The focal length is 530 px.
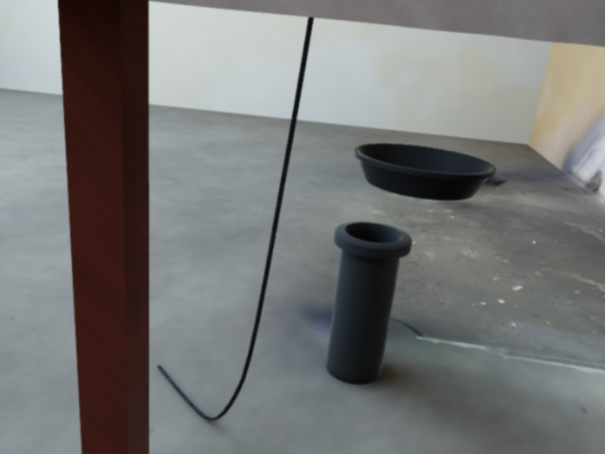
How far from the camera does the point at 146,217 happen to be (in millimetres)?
552

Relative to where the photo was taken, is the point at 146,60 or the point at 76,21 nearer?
the point at 76,21

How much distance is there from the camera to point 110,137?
0.480 meters

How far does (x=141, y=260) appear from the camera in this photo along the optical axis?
557mm

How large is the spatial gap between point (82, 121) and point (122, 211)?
87 millimetres

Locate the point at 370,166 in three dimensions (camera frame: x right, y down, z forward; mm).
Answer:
(260, -230, 2031)

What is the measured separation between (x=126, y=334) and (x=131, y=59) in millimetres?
270

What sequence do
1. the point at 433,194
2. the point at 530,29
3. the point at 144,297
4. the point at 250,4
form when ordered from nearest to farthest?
the point at 530,29, the point at 250,4, the point at 144,297, the point at 433,194

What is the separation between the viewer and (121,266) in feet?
1.703

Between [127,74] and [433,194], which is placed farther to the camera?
[433,194]

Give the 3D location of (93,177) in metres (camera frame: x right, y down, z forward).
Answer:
(-0.193, -0.046, 0.495)

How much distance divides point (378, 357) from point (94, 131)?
59.6 centimetres

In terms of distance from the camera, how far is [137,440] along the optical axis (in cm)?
61.5

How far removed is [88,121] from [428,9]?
32.9 centimetres

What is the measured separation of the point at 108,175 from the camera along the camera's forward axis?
49.1 centimetres

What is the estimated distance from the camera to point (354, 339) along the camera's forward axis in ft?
2.829

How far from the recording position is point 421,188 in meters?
1.945

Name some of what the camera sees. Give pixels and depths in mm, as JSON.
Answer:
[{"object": "black power cord", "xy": [296, 100], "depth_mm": 580}, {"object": "dark grey cylinder", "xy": [357, 364], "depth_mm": 876}]
